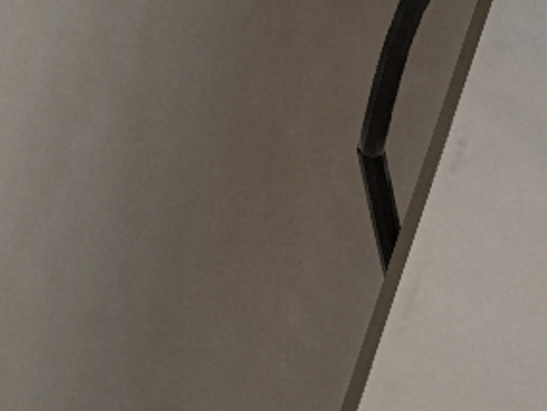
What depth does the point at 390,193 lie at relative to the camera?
0.47 metres

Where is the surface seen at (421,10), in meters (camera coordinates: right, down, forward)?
(0.016, -0.021, 0.446)

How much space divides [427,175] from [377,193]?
0.05m

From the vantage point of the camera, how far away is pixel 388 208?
47.2 cm

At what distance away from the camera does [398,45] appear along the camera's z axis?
45.0cm

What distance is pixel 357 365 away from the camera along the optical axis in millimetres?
406

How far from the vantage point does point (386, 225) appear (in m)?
0.47

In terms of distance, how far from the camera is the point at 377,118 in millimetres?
460

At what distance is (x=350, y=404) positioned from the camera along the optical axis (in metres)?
0.40

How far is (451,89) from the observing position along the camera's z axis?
43.1 centimetres

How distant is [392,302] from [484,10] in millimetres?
42

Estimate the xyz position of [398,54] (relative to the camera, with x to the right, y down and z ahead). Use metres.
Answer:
(0.014, -0.017, 0.451)

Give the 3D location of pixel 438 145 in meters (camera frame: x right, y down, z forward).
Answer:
(0.017, -0.006, 0.425)

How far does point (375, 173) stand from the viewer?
467 mm
